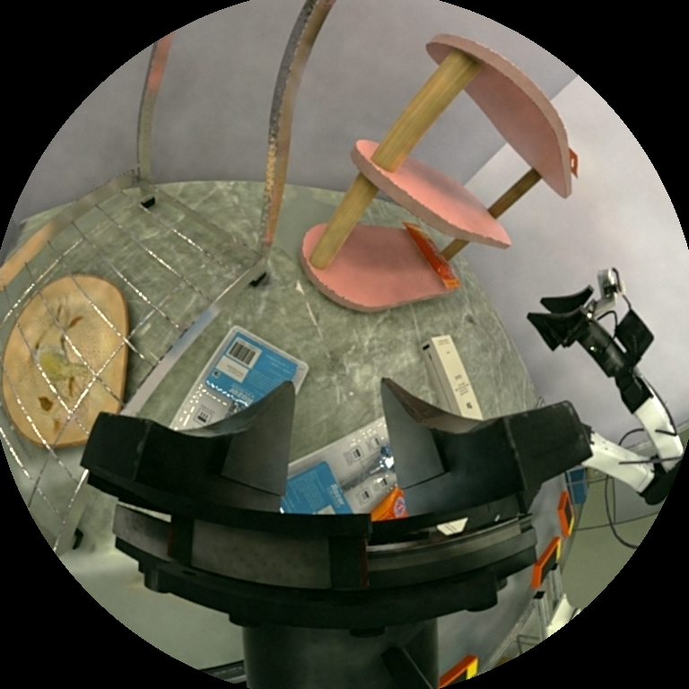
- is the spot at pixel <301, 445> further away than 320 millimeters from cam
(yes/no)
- No.
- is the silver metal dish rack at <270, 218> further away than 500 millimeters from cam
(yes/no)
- No.
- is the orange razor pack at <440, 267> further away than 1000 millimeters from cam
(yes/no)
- No.
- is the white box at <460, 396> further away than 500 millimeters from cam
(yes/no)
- No.
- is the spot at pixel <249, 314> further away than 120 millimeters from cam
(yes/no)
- Yes.
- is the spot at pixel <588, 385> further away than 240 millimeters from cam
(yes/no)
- Yes.
